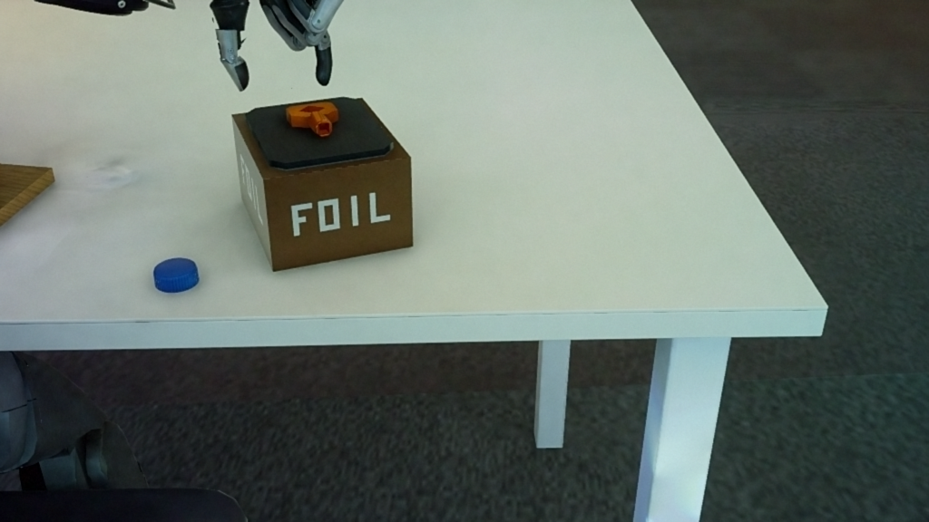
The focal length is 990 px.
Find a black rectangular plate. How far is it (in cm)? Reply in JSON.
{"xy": [274, 132], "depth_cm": 73.9}
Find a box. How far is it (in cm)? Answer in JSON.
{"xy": [293, 204], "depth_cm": 70.1}
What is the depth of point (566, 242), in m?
0.766
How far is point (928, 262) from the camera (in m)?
2.234
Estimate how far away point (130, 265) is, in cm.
73.1
